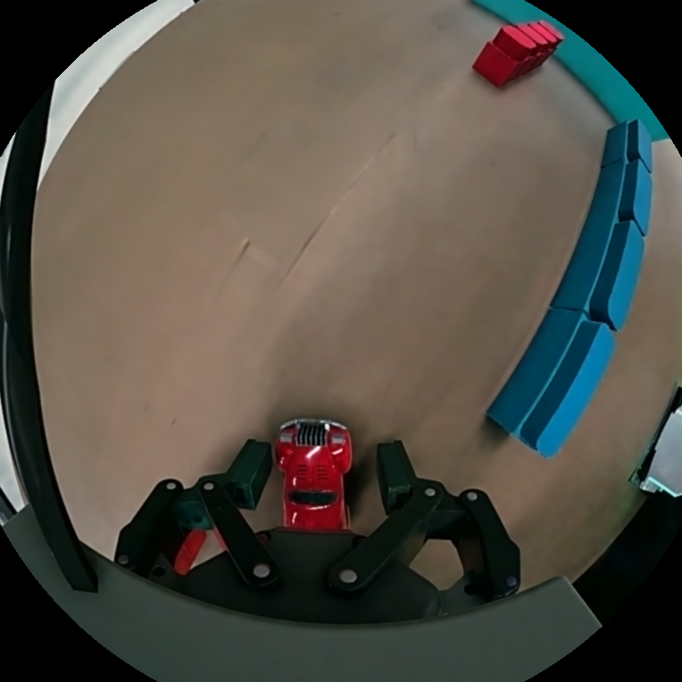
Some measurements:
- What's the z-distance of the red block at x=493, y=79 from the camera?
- Estimated at 0.126m.
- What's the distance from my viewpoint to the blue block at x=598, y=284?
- Close to 0.119m.
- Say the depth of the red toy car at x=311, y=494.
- The camera is 0.146m from the red toy car at x=311, y=494.
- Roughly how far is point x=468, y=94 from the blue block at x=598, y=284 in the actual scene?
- The distance is about 0.181m.
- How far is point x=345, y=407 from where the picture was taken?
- Roughly 0.172m from the viewpoint.
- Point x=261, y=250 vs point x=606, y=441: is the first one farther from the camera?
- Nope
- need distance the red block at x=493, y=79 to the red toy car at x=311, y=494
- The distance is about 0.362m.
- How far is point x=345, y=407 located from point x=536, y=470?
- I get 0.201m.
